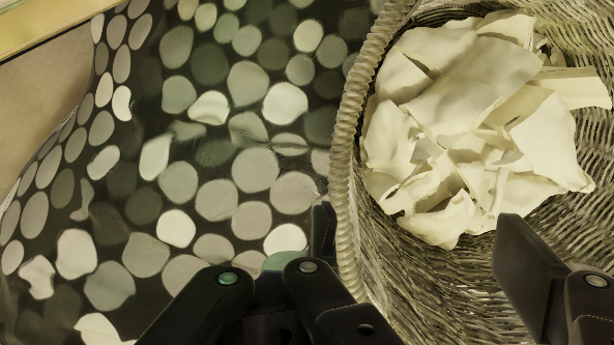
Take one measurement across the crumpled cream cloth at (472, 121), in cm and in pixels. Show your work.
Physical span ≈ 19.2 cm
Edge pixels: (359, 168), (596, 71)
Span in the image = √((596 - 359)² + (168 - 71)²) = 256 px
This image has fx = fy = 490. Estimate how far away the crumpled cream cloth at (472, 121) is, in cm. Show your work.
Depth = focal length × physical span / span in the image = 490 × 19.2 / 256 = 36.8 cm
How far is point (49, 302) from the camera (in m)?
0.539
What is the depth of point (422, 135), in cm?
35.2
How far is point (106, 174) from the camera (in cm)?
52.3
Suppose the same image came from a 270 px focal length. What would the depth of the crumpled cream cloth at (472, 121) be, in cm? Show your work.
Depth = focal length × physical span / span in the image = 270 × 19.2 / 256 = 20.2 cm
